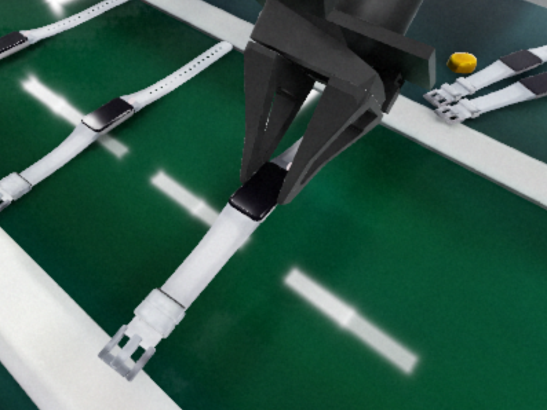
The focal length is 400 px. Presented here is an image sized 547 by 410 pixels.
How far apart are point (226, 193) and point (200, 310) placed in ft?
0.306

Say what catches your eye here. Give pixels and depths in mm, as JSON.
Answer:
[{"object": "white watch strap", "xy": [148, 95], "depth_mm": 363}]

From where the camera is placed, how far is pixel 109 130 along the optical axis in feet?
1.099

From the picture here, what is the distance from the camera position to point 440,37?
1.467 ft

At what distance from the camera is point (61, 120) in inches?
13.60

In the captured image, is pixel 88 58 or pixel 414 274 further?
pixel 88 58

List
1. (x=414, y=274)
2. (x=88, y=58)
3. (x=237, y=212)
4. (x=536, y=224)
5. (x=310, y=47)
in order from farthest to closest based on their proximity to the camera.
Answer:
1. (x=88, y=58)
2. (x=536, y=224)
3. (x=414, y=274)
4. (x=237, y=212)
5. (x=310, y=47)

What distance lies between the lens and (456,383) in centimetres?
24.2

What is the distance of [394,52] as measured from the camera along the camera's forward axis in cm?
18.9

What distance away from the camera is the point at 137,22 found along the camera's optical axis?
0.438 m

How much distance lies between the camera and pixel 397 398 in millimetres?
235

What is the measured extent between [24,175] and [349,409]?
282 millimetres

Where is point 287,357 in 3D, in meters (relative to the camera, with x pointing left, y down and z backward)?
(-0.008, 0.090, -0.244)

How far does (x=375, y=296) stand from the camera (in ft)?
0.885

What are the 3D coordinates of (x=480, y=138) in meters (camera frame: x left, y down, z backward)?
(-0.178, -0.058, -0.355)

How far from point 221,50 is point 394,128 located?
7.61 inches

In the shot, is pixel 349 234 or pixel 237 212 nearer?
pixel 237 212

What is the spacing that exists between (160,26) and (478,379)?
431 mm
